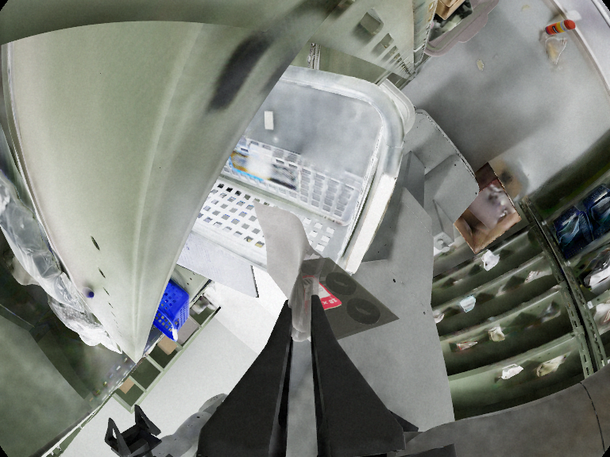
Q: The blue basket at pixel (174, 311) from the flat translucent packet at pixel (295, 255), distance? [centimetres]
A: 62.5
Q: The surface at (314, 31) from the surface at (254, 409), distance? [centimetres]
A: 9.7
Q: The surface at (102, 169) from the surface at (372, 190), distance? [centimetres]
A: 17.2
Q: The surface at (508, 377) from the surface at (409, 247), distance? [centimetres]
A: 77.2
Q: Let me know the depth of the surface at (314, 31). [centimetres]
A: 4.5
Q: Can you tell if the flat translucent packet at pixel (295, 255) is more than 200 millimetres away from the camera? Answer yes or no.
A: No.
